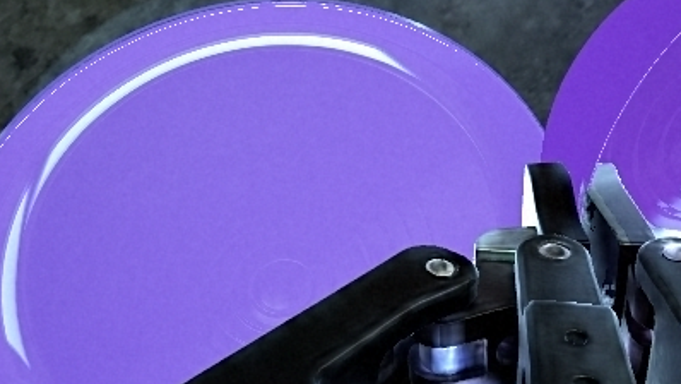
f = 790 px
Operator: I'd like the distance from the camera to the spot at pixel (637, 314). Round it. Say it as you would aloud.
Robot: Twelve centimetres
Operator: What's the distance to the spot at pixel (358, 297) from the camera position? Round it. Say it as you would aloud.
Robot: Eleven centimetres
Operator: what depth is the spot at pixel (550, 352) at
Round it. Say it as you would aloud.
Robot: Nine centimetres
